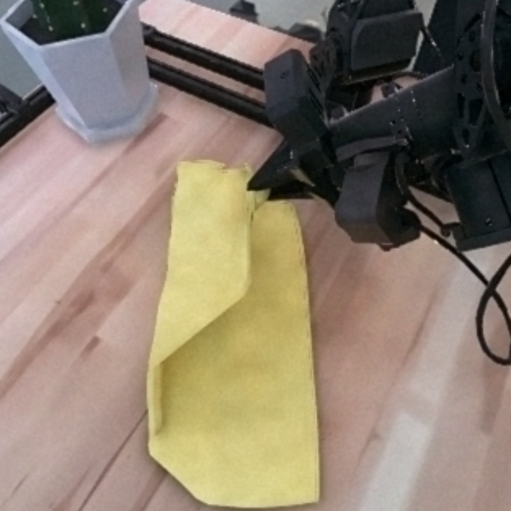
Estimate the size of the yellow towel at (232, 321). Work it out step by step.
Actual size ≈ 27.8 cm
Endpoints: (232, 169), (232, 505)
Size in pixels = 505 − 169 = 336 px
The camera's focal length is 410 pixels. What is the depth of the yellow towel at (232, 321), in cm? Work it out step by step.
Depth = focal length × actual size ÷ size in pixels = 410 × 27.8 ÷ 336 = 33.9 cm
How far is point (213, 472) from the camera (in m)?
0.32
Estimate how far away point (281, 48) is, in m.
0.61
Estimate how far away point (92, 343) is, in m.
0.39
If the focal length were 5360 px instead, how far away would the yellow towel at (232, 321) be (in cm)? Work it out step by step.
Depth = focal length × actual size ÷ size in pixels = 5360 × 27.8 ÷ 336 = 443.5 cm
